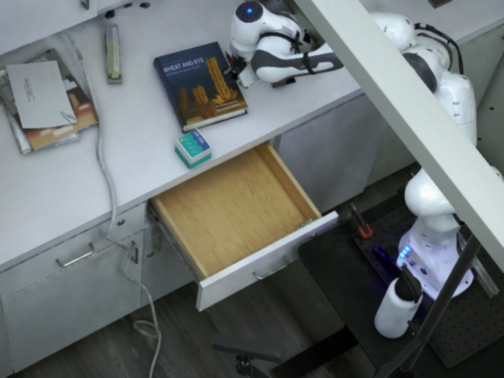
**What's the distance from my viewpoint to the magazine seen at (82, 115)?
(a) 2.5 feet (b) 5.3 feet (c) 11.4 feet**
(c)

**What's the distance from my viewpoint to the white bottle seen at (393, 326)?
(a) 6.0 feet (b) 10.7 feet**
(b)

**What's the distance from my viewpoint to the thick book seen at (198, 85)?
(a) 35.0 feet (b) 60.9 feet (c) 20.1 feet (d) 11.5 feet**
(d)

**What's the distance from my viewpoint to the envelope seen at (35, 96)?
(a) 11.4 feet (b) 3.5 feet (c) 6.3 feet**
(a)

**I need the width of the envelope seen at (35, 96).
(a) 0.9 feet (b) 0.5 feet (c) 1.9 feet (d) 0.2 feet**
(b)

